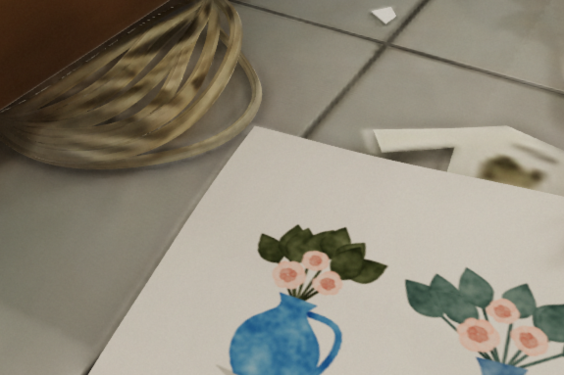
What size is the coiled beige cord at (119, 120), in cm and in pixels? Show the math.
Actual size ≈ 12.4 cm
Edge pixels: (49, 163), (241, 48)
Size in pixels = sqrt((241 - 49)^2 + (163 - 48)^2) = 224 px
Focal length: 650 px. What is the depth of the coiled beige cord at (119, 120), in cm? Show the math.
Distance = focal length * actual size / size in pixels = 650 * 12.4 / 224 = 36.0 cm
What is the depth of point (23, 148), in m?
0.349
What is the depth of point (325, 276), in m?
0.279
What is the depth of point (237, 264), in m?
0.287
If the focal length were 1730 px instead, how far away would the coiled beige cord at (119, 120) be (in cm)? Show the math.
Distance = focal length * actual size / size in pixels = 1730 * 12.4 / 224 = 95.8 cm
